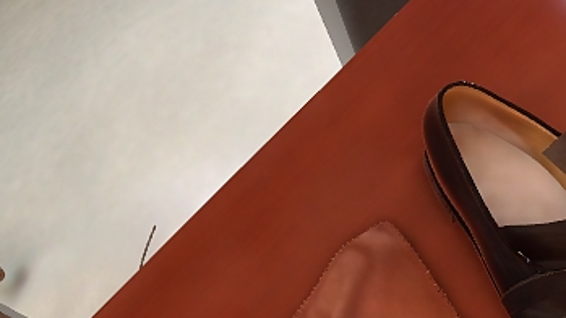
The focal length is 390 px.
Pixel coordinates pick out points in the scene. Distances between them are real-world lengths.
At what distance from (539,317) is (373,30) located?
40.5 centimetres

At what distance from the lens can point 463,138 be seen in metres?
0.318

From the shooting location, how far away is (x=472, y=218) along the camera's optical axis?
27.6 centimetres

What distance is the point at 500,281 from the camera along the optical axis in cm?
27.4

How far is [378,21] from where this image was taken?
536 millimetres

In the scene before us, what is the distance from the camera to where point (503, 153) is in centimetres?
30.5

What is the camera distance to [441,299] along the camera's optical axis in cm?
30.9

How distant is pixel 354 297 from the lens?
0.321 metres

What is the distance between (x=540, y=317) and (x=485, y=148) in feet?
0.379

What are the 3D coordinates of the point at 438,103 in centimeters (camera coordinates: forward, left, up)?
(26.7, -10.3, 4.2)

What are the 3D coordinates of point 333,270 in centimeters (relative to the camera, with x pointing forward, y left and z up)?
(33.8, -3.8, -8.4)

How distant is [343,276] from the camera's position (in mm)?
330

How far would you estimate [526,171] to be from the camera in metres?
0.296

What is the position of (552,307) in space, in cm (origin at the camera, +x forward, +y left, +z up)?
(24.5, -14.9, -7.8)
